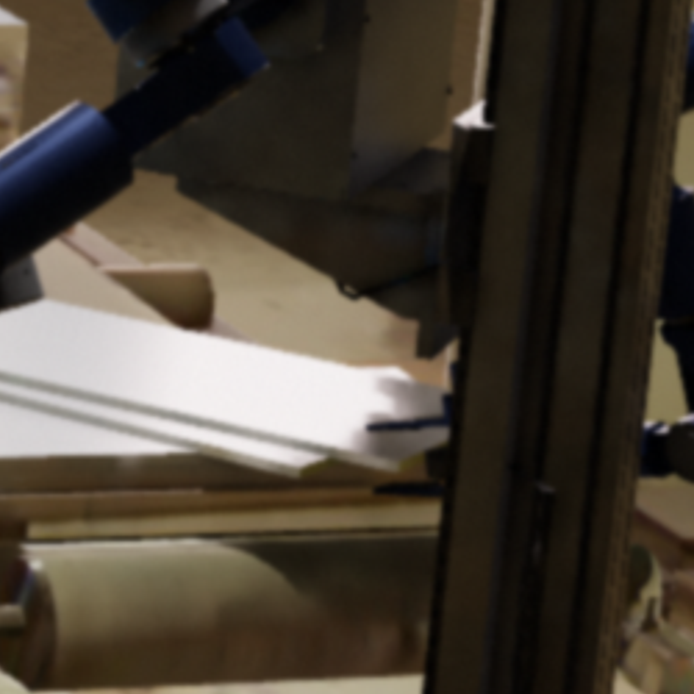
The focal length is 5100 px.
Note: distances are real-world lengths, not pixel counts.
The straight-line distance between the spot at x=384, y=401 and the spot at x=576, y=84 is 2 ft.
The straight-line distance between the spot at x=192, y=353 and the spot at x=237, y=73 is 3 ft.
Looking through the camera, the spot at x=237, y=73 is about 11 ft away.
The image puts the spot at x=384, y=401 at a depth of 14 ft.
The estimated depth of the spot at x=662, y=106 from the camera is 12 ft.
